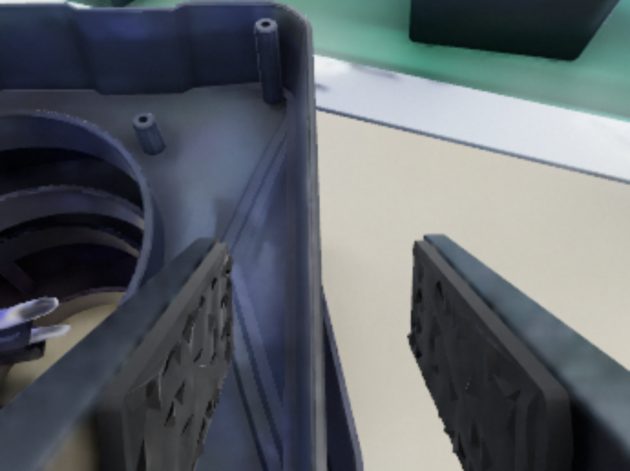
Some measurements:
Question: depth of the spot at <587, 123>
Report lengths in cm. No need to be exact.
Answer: 32

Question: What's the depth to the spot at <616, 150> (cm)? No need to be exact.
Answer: 31

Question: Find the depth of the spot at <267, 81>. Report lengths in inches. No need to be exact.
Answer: 6

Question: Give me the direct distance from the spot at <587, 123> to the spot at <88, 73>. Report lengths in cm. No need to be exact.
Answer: 31

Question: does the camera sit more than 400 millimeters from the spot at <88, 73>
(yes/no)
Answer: no

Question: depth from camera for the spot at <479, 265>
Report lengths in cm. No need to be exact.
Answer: 7

